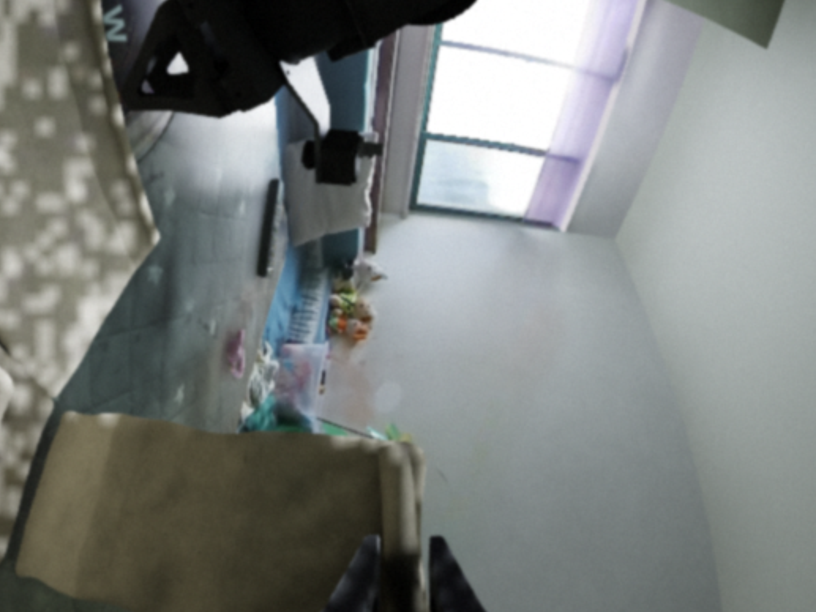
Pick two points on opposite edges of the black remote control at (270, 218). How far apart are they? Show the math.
Physical size ≈ 15.2 cm
Opposite edges: (263, 277), (276, 178)
Apparent size = √((276 − 263)² + (277 − 178)²) = 100 px
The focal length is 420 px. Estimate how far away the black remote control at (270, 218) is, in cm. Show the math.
Distance from the camera = focal length × physical size / apparent size = 420 × 15.2 / 100 = 63.8 cm
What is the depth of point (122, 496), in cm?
12.2
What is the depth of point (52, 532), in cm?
11.7
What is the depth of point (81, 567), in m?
0.098
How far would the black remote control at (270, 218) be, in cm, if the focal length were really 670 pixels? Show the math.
Distance from the camera = focal length × physical size / apparent size = 670 × 15.2 / 100 = 101.8 cm
